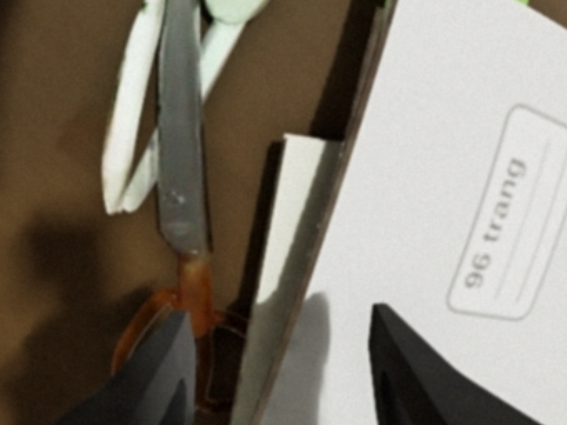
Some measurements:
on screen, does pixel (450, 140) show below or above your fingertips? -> Pixel (450, 140) appears above the fingertips in the picture.
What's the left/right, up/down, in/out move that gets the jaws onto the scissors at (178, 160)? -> 30 mm to the left, 13 mm up and 58 mm forward, gripper frame.
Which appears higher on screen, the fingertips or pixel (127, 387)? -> In the photo, the fingertips appear higher than pixel (127, 387).
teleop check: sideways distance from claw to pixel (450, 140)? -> Should be 48 mm to the right.
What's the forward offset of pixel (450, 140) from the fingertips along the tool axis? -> Pixel (450, 140) is 43 mm ahead.
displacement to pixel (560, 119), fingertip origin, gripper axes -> That's 90 mm to the right, 28 mm up and 53 mm forward.
